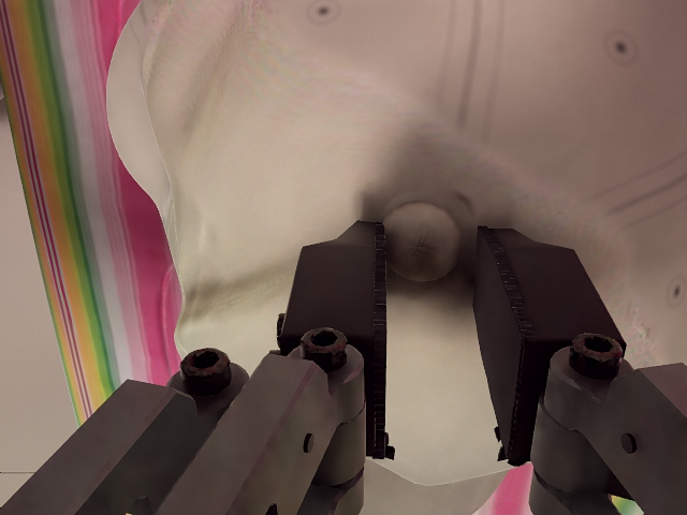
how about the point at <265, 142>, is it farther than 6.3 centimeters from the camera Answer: yes
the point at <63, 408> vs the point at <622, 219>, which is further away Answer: the point at <63, 408>
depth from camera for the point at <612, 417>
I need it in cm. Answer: approximately 6.4 centimeters
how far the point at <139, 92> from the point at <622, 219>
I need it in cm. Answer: approximately 11.6 centimeters
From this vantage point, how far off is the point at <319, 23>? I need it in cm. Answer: approximately 12.2 centimeters
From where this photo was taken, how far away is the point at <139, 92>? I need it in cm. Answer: approximately 16.0 centimeters
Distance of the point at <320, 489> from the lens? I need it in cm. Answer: approximately 7.8 centimeters
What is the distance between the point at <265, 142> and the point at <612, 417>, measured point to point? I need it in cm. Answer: approximately 8.1 centimeters
